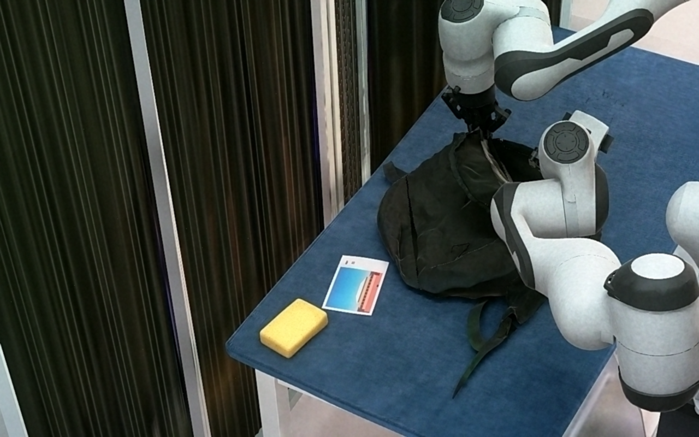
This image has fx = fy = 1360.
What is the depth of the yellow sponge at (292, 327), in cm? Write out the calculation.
True size: about 11.0 cm
Endpoints: (270, 348), (316, 307)
Apparent size = sqrt((316 - 270)^2 + (348 - 307)^2) = 62 px
Depth = focal length * true size / apparent size = 1360 * 11.0 / 62 = 241.3 cm
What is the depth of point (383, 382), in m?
2.278
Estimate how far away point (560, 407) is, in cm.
222.5
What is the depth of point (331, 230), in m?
2.564
